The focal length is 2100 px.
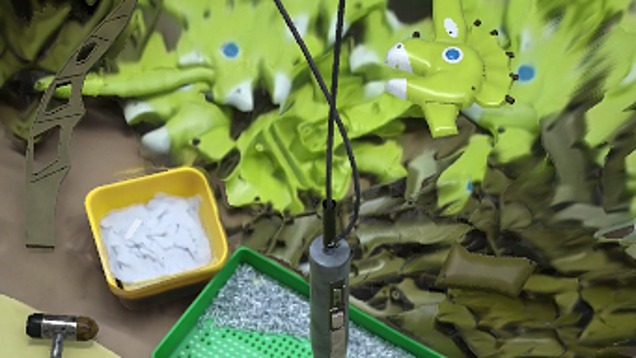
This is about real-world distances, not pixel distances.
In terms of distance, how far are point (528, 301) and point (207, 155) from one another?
1.136 ft

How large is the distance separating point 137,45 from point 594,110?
1.507ft

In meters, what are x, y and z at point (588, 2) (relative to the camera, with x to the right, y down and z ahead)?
(0.281, -0.184, 2.176)

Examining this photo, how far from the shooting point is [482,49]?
2.084 m

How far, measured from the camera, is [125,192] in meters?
1.996

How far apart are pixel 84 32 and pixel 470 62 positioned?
384 mm

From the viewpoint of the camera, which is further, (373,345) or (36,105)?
(36,105)

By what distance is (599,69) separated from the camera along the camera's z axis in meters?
2.103

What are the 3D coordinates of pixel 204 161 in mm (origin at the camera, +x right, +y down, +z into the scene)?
(-110, -17, 2033)

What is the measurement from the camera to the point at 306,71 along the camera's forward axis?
2.095 metres

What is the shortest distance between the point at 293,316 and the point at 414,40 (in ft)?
1.053

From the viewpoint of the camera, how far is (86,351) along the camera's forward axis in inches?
76.19

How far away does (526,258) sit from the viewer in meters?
1.950

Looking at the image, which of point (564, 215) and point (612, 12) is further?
point (612, 12)

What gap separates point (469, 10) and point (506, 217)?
0.898ft

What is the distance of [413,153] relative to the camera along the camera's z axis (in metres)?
2.042

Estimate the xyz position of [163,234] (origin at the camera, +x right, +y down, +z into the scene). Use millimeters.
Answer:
(-146, 52, 1988)

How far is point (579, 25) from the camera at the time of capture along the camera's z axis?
2.148 metres

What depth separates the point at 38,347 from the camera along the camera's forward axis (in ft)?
6.355

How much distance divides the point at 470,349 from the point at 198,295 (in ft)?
0.837
